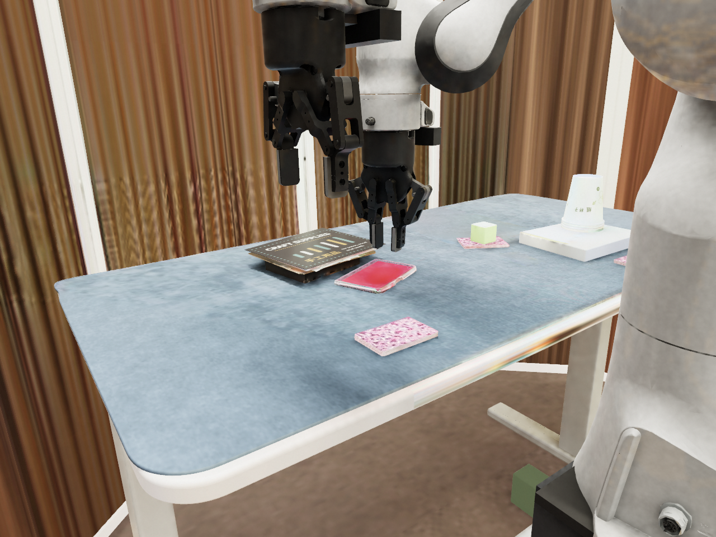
Q1. Which is nearer to the camera, would you say: the white book at (x=563, y=239) or point (x=279, y=126)?
A1. It's point (x=279, y=126).

Q2. Find the distance between the black packaging card at (x=341, y=246) and the camera.
A2. It's 91.8 cm away.

Q3. distance from camera to the white paper cups at (x=589, y=188)?
A3. I'd estimate 98.8 cm.

Q4. i need the depth for point (x=446, y=72)
A4. It's 58.5 cm away.

Q5. What's the depth of point (x=668, y=8) in this frame?
A5. It's about 21.2 cm away.

Q6. Which is farther away in this picture, point (x=308, y=135) or point (x=648, y=349)?
A6. Point (x=308, y=135) is the farther one.

